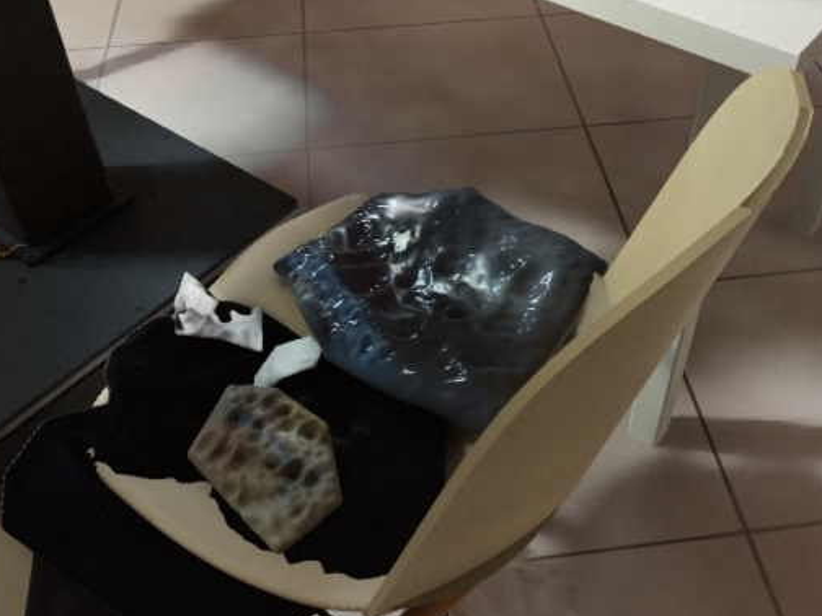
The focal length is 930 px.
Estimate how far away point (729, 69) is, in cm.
91.1
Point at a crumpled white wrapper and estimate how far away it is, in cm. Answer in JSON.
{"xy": [193, 290], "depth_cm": 93.4}
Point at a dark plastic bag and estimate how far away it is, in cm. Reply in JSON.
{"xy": [485, 302], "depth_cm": 90.8}
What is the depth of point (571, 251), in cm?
95.2
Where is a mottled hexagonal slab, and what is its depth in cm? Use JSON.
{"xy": [266, 439], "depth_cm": 79.0}
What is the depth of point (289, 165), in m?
1.815
